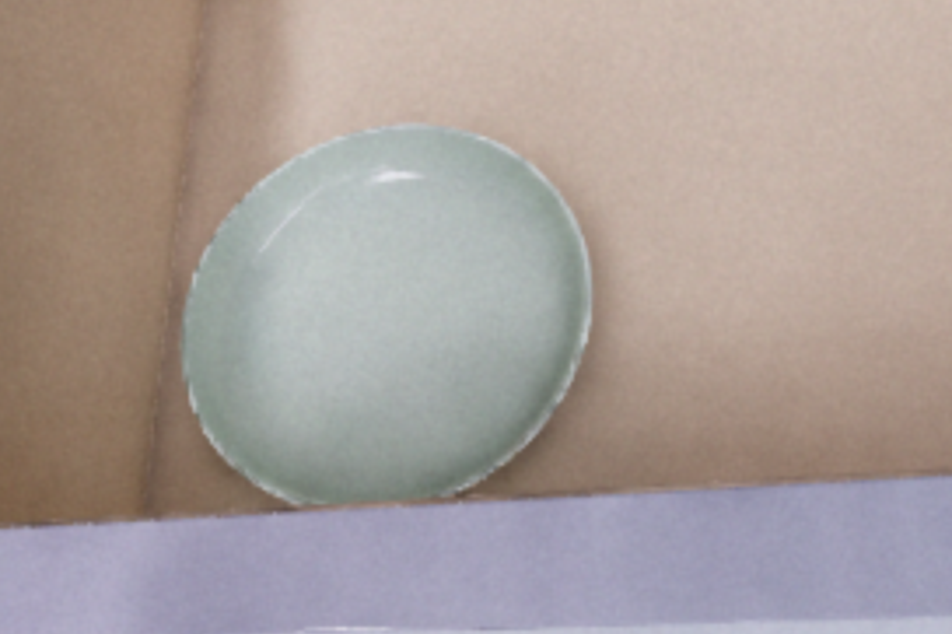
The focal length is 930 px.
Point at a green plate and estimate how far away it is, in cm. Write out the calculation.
Pixel: (369, 281)
Edge pixels: (182, 313), (591, 313)
Apparent size = 591 - 182 = 409 px
Physical size ≈ 19.9 cm
Distance = focal length × physical size / apparent size = 930 × 19.9 / 409 = 45.2 cm
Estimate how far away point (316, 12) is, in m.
0.55
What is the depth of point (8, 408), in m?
0.36
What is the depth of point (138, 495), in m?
0.45
